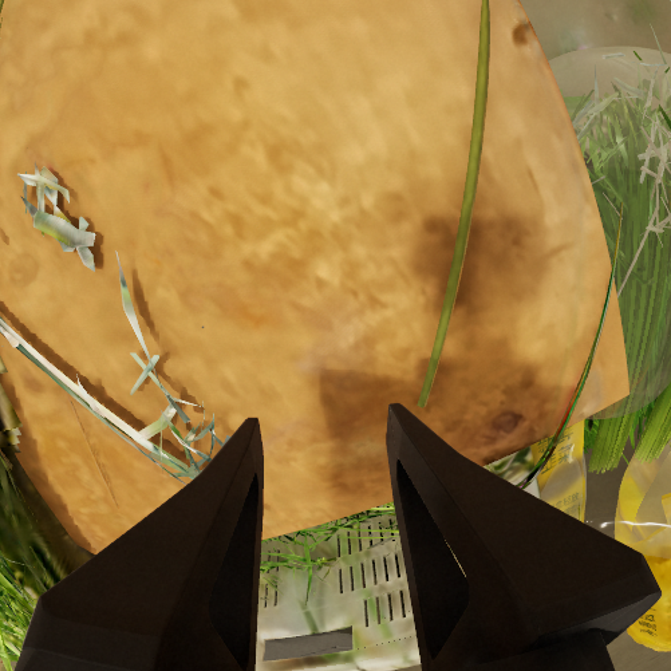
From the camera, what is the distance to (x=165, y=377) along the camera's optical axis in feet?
0.56

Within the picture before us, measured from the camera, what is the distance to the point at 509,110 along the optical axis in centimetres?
13.1

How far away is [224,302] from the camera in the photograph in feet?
0.52

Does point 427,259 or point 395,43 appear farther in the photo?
point 427,259

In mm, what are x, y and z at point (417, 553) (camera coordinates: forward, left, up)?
(91, -19, -49)

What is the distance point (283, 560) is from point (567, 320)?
1.428ft

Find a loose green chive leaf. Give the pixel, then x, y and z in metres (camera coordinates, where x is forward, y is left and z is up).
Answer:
[482,60], at (0.122, -0.050, 0.091)

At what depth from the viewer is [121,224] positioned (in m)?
0.14

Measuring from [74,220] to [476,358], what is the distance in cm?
16.6

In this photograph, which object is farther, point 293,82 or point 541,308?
point 541,308

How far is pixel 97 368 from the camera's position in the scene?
6.65 inches

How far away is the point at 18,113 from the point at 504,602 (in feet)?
0.66

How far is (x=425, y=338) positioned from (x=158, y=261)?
4.09 inches

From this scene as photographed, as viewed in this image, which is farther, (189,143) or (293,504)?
(293,504)

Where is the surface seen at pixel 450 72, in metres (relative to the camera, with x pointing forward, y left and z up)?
(0.126, -0.040, 0.087)

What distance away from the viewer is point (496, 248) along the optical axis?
0.499 feet

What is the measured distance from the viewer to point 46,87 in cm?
12.0

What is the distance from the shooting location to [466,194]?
14.2 centimetres
